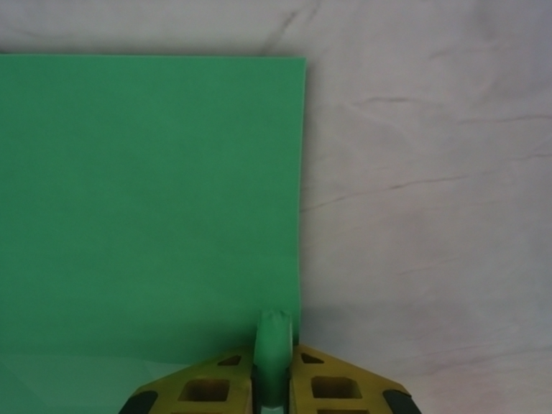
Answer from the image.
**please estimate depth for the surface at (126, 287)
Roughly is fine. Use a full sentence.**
The estimated depth of the surface at (126, 287) from the camera is 11 centimeters.

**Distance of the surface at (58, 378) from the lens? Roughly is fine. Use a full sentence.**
From the viewpoint of this photo, the surface at (58, 378) is 15 centimeters away.

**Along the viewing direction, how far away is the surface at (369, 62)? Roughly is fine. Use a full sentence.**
Looking through the camera, the surface at (369, 62) is about 7 centimeters away.

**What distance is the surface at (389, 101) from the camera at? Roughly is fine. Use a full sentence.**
The surface at (389, 101) lies at roughly 8 centimeters from the camera.

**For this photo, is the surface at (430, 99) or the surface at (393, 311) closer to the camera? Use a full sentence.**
Between the surface at (430, 99) and the surface at (393, 311), the one more in the foreground is the surface at (430, 99).

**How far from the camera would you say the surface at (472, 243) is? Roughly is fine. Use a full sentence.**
The image puts the surface at (472, 243) at a depth of 11 centimeters.

